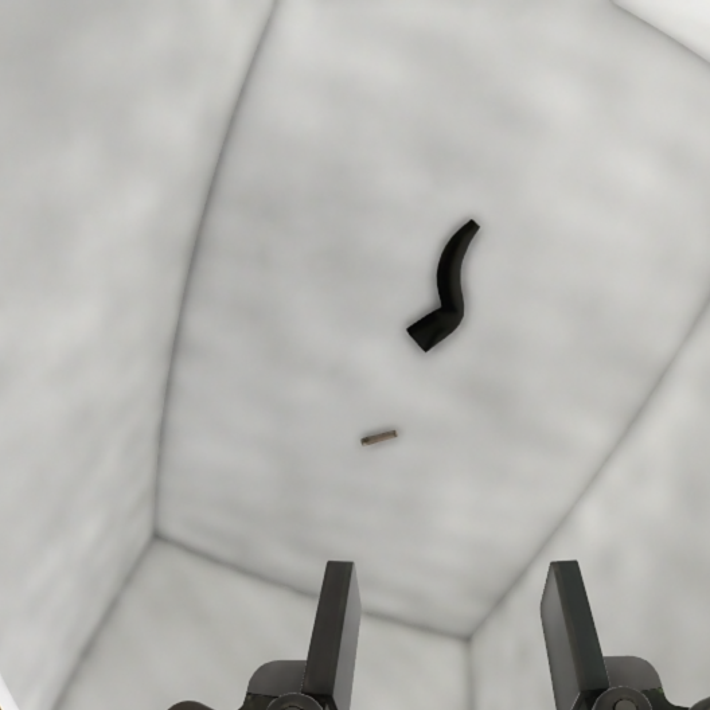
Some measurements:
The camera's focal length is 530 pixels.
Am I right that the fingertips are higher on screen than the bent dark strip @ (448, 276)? no
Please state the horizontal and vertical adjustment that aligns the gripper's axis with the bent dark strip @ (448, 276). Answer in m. right 0.006 m / down 0.015 m
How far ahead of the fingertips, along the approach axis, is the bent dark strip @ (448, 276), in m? 0.293 m
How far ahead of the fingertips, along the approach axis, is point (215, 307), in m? 0.305 m
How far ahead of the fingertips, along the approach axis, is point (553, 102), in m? 0.306 m
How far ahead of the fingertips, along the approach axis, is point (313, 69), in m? 0.311 m
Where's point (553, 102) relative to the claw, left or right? right
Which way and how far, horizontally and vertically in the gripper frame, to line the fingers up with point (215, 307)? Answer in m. left 0.188 m / down 0.041 m
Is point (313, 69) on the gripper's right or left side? left
